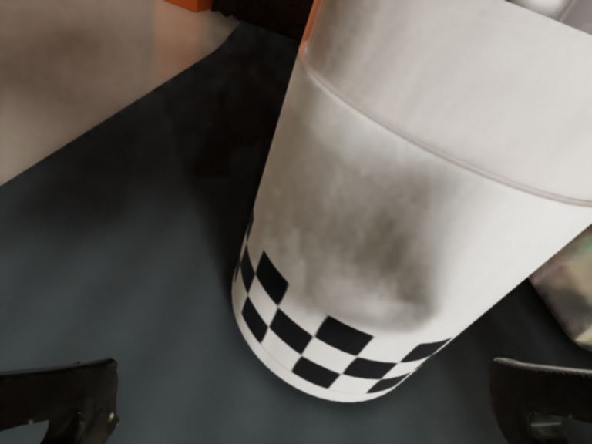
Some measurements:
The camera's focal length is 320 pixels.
Prompt: Depth estimate for the spot at (221, 206), please. I need it in inches. No need to be exact. Just the number.
Response: 9

Prompt: For the white cutlery container at (324, 277) and the spot at (546, 214), which is farther from the camera?
Response: white cutlery container at (324, 277)

Prompt: What depth would a depth sensor at the camera report for the spot at (517, 268) (inches)? No need to be exact. Just the number.
Response: 3

Prompt: How far off is the spot at (43, 193) from whoever took this picture (inches)? No need to be exact. Just the number.
Response: 8

